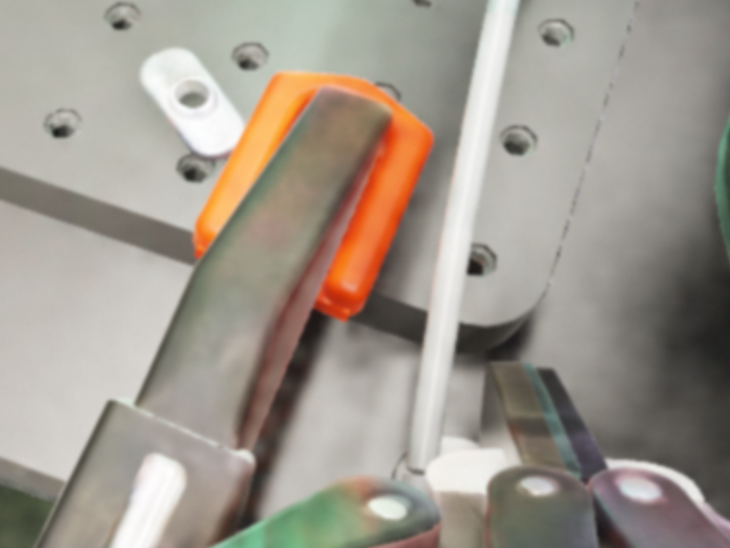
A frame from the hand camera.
What depth does the camera see the spot at column 38, row 124 at?
188 mm.

What's the camera depth reading for the white oblong plate at column 205, row 130?
I'd say 186 mm.

how far is the spot at column 28, row 120 from the white oblong plate at column 205, row 130 in real life
Somewhere around 32 mm.

What's the distance to the spot at column 28, row 120 from the camera position?
Around 189 mm.

Let me know whether the spot at column 309, row 232 is farther from the camera than 300 mm.
No.

Measure the straight-line distance from the spot at column 79, row 105 to the spot at column 38, row 124.
I'd say 8 mm.

Could you estimate how far the spot at column 358, row 291 is from the camera?
Around 166 mm.

What's the camera depth reading for the spot at column 389, row 497?
Looks like 122 mm.

